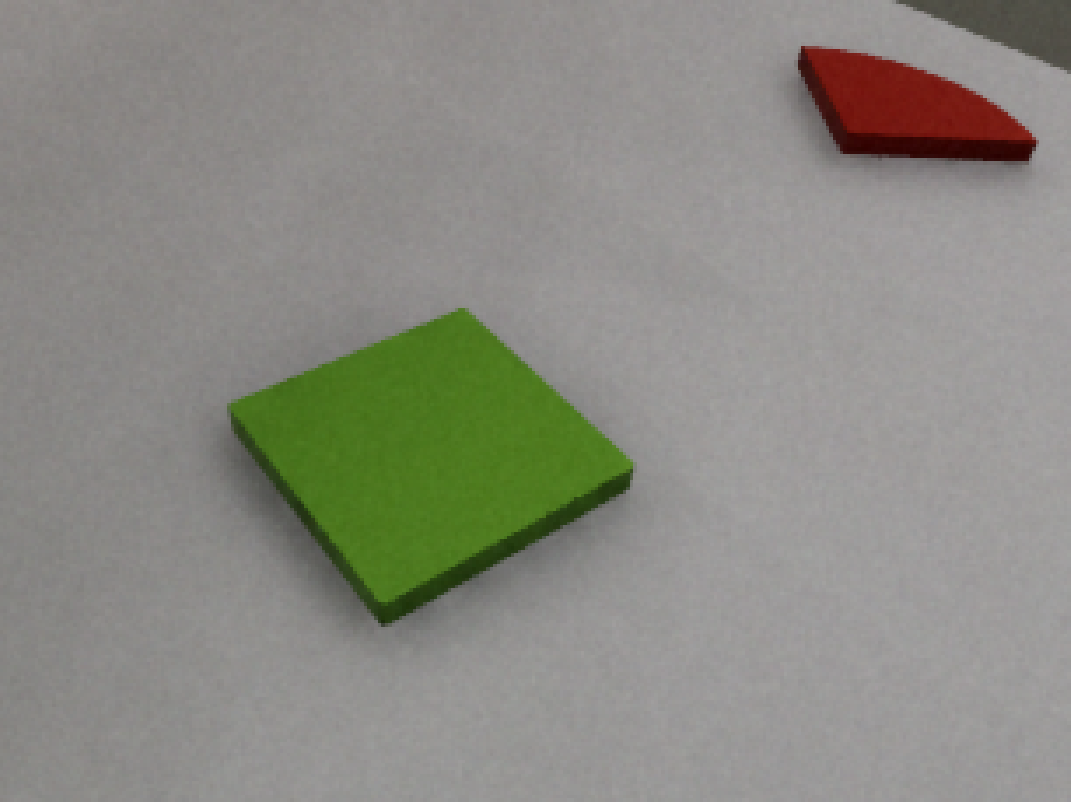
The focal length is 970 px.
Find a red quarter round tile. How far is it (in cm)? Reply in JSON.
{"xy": [869, 124], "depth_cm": 12.3}
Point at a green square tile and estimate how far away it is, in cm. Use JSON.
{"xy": [456, 499], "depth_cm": 7.6}
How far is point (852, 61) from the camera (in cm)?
13.5
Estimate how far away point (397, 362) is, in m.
0.09
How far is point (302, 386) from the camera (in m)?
0.08
